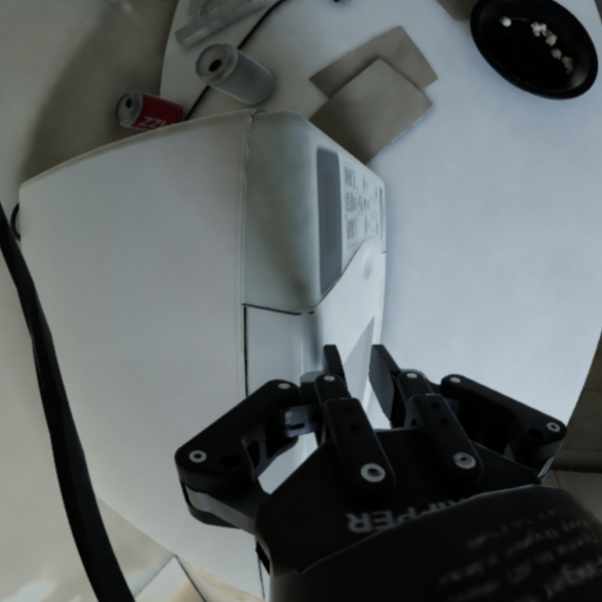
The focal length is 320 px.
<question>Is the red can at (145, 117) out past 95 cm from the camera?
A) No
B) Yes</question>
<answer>A</answer>
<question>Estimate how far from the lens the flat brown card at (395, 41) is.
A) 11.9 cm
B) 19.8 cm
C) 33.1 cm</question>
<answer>C</answer>
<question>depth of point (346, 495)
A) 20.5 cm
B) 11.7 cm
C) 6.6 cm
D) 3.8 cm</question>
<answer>C</answer>
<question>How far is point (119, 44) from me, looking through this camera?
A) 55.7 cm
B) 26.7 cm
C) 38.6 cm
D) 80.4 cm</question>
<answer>C</answer>
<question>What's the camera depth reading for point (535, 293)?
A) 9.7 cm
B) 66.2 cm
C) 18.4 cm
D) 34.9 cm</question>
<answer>D</answer>
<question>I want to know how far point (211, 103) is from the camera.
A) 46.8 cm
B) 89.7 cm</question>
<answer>A</answer>
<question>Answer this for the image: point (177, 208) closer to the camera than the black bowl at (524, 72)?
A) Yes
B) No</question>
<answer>A</answer>
